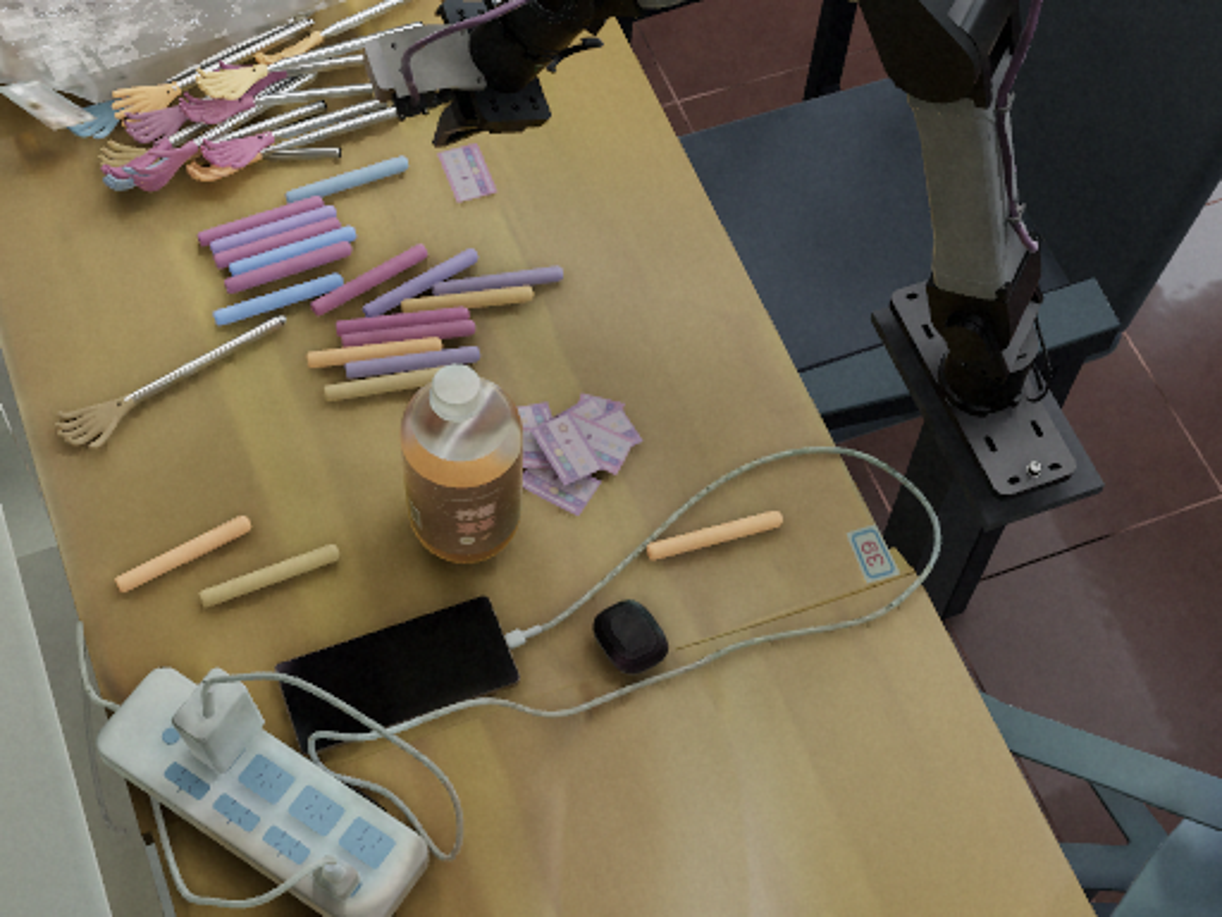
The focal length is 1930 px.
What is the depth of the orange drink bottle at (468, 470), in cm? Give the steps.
Real size ≈ 8.5 cm
Edge pixels: (403, 477), (522, 466)
Size in pixels = √((522 - 403)² + (477 - 466)²) = 120 px
Depth = focal length × real size / size in pixels = 1930 × 8.5 / 120 = 136.7 cm
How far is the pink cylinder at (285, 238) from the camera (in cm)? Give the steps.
Real size ≈ 10.7 cm
Edge pixels: (214, 262), (338, 221)
Size in pixels = √((338 - 214)² + (262 - 221)²) = 131 px
Depth = focal length × real size / size in pixels = 1930 × 10.7 / 131 = 157.6 cm
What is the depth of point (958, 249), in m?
1.355
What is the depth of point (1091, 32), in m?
1.837
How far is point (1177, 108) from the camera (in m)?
1.744
